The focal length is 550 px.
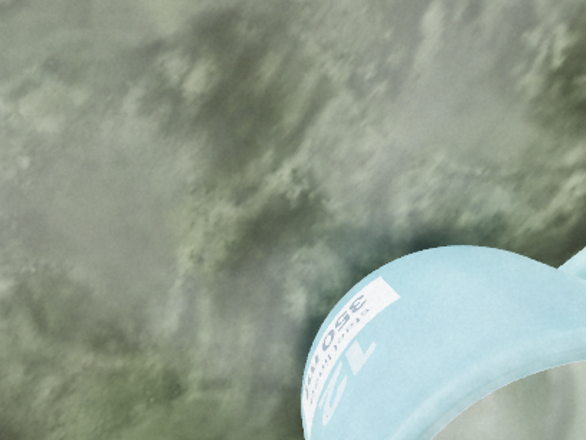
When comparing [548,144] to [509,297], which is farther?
[548,144]

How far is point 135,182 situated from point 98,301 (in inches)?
1.48

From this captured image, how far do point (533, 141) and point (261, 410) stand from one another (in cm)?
11.2

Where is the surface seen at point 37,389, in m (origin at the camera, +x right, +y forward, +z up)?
(-0.078, 0.164, -0.052)

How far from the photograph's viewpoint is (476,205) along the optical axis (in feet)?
0.536

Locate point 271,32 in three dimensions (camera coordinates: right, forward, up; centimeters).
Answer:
(-0.6, 15.8, 5.3)

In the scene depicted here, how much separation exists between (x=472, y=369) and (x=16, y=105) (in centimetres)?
14.3

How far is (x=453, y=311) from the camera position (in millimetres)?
99

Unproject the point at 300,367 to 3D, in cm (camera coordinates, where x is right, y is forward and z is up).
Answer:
(0.2, 16.6, -4.5)

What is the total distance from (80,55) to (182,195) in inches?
1.94

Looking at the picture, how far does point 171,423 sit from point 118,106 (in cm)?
9.6

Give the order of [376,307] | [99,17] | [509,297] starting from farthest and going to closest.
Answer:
1. [99,17]
2. [376,307]
3. [509,297]

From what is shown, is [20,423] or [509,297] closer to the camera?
[509,297]

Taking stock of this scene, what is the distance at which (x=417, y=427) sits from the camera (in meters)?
0.078

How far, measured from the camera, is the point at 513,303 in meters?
0.093

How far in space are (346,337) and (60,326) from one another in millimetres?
91

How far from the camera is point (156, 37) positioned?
0.157 metres

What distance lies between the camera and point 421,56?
0.160m

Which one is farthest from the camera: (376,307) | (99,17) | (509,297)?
(99,17)

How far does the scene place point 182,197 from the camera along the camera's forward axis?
0.528ft

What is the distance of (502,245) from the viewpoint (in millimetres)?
165

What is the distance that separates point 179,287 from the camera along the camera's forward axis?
0.163 m

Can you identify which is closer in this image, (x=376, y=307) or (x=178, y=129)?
(x=376, y=307)
